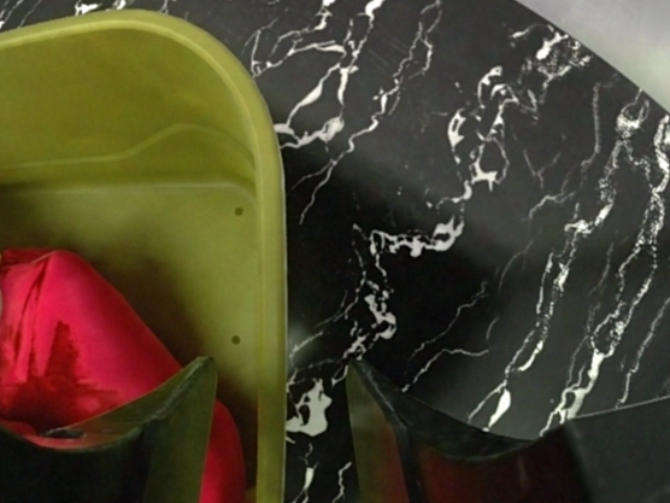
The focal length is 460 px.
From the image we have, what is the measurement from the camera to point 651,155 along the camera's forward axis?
0.307 metres

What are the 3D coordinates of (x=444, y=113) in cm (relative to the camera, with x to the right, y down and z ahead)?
(7.9, -9.6, 31.1)

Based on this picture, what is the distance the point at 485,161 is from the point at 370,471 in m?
0.252

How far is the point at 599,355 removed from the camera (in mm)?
296

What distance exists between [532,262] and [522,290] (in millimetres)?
20

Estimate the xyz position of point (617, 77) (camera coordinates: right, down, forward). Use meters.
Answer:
(0.237, -0.138, 0.312)

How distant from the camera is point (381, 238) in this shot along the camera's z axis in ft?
0.999

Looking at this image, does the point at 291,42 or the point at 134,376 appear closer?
the point at 134,376

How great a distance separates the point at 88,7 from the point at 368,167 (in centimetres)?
28.5

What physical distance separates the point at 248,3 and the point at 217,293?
226 mm

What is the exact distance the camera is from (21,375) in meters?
0.197

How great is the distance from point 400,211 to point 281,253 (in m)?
0.184

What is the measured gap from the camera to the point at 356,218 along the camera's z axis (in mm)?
306

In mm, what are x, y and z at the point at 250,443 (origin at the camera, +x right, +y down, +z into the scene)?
(-56, 132, 292)

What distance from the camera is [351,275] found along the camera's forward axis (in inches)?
11.92

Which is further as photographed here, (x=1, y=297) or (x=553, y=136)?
(x=553, y=136)

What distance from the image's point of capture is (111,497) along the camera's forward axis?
59 mm

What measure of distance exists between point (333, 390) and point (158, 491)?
0.747 feet

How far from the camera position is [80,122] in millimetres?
220

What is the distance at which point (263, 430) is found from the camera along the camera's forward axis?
129 mm

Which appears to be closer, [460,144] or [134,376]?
[134,376]
